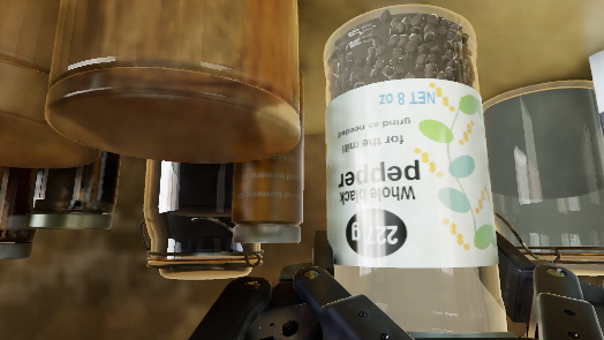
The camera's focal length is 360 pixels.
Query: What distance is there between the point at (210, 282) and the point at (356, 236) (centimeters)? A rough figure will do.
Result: Around 28 cm.
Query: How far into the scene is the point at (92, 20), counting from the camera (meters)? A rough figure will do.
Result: The camera is 0.12 m from the point at (92, 20).
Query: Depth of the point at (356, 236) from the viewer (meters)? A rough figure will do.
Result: Its depth is about 0.13 m.
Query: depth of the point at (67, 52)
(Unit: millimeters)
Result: About 119 mm from the camera.
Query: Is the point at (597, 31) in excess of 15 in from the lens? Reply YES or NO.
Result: NO
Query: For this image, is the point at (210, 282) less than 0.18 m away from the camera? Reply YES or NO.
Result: NO
